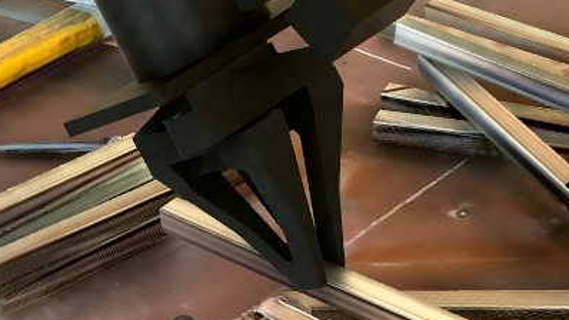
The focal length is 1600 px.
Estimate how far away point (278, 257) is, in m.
0.62
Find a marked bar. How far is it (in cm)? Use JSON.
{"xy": [471, 92], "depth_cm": 76.1}
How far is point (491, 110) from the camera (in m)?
0.75
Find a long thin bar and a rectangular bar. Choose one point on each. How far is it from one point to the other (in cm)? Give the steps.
Long thin bar: pixel (127, 156), depth ≈ 75.0 cm
Rectangular bar: pixel (399, 129), depth ≈ 76.9 cm
Gap across the image ≈ 13.0 cm
Depth gap = 76.9 - 75.0 = 1.9 cm
Straight-line distance = √(gap across the image² + depth gap²) = √(13.0² + 1.9²) = 13.1 cm
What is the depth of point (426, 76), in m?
0.79
